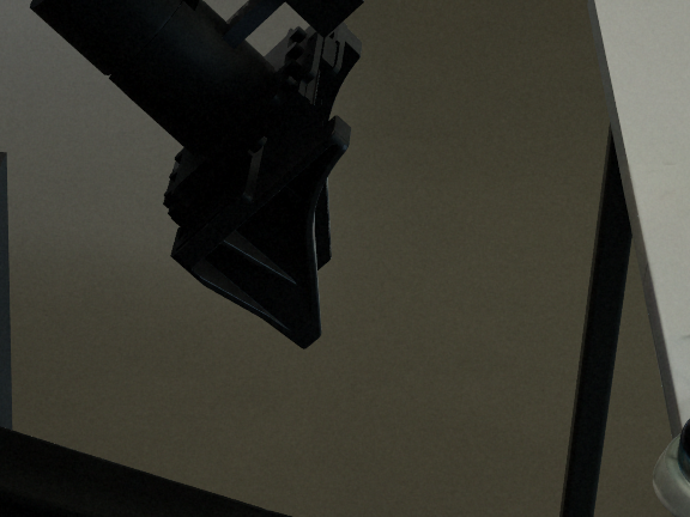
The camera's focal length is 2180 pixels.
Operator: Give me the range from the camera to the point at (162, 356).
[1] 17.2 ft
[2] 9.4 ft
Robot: 2
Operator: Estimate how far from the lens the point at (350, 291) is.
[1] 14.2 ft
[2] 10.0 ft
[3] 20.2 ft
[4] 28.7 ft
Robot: 2
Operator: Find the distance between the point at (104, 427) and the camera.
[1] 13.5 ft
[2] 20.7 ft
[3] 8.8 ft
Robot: 3
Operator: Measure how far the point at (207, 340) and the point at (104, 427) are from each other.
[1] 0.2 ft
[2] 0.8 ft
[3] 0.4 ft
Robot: 2
